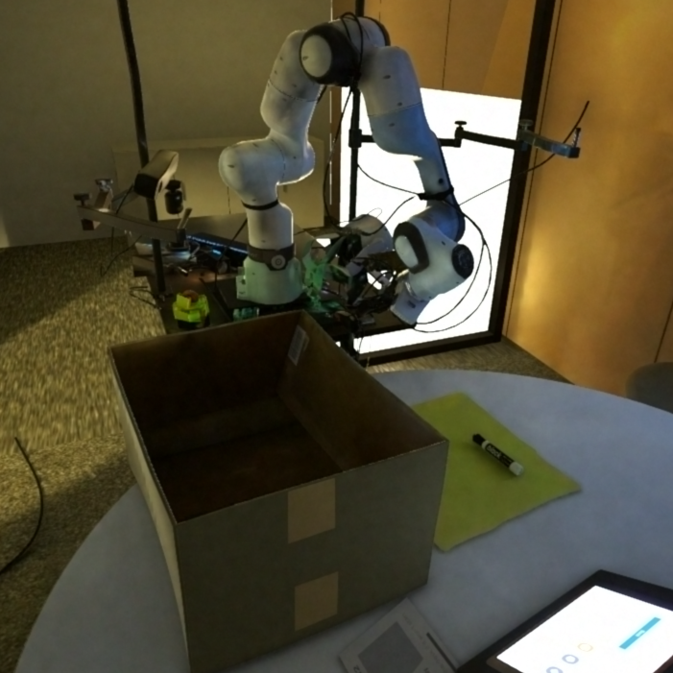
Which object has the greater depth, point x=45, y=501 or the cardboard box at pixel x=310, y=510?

In terms of distance to the camera, between point x=45, y=501 and the cardboard box at pixel x=310, y=510 the larger belongs to point x=45, y=501.

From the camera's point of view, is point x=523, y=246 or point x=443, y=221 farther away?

Seen from the camera, of point x=443, y=221 and point x=523, y=246 the further one is point x=523, y=246.

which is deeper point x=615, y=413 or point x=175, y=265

Comparing point x=175, y=265 and point x=615, y=413, the more distant object is point x=175, y=265.

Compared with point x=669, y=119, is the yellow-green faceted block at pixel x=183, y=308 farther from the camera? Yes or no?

no

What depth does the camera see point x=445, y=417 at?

The camera sees point x=445, y=417 at a depth of 1.23 m.

